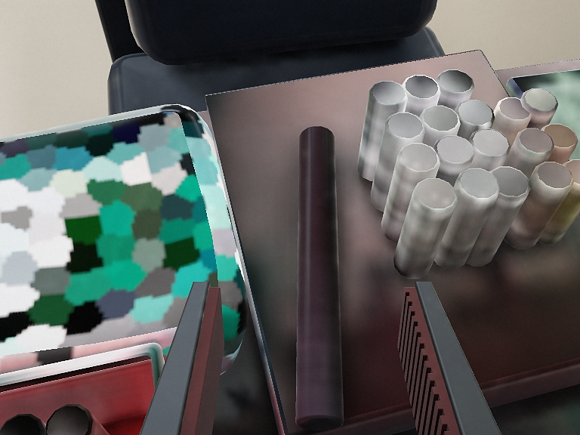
the black stick at (x=328, y=390) z distance from camera	20cm
the point at (x=360, y=413) z distance from camera	22cm
the point at (x=120, y=122) z distance from camera	27cm
the point at (x=35, y=236) z distance from camera	24cm
the point at (x=154, y=428) z distance from camera	12cm
the point at (x=115, y=356) z distance from camera	21cm
